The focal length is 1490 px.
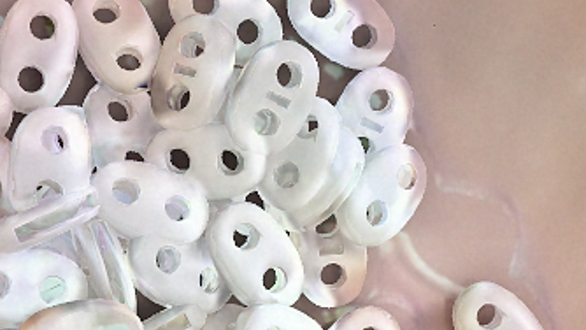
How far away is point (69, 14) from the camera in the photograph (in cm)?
28.5

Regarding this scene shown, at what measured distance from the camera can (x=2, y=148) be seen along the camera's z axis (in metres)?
0.275

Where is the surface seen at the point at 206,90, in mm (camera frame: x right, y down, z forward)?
(-16, -14, 281)

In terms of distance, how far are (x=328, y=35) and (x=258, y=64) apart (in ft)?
0.069

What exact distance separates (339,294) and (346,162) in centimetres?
2.7

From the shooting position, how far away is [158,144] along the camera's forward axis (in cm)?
28.5

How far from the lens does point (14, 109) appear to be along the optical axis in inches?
11.19

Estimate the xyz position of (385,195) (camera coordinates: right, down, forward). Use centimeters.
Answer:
(1.8, 0.6, 29.2)

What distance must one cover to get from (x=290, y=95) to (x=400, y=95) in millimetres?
25

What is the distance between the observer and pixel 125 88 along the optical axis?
0.941 feet

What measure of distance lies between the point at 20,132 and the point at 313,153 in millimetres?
55

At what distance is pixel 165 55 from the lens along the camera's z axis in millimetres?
286

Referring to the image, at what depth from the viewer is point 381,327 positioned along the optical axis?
0.294 meters

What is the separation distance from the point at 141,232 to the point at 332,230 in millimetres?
42

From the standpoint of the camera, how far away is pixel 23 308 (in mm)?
269

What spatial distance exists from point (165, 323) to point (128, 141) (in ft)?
0.117

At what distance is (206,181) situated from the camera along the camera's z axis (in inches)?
11.19

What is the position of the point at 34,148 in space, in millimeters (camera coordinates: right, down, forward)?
(-47, -3, 273)
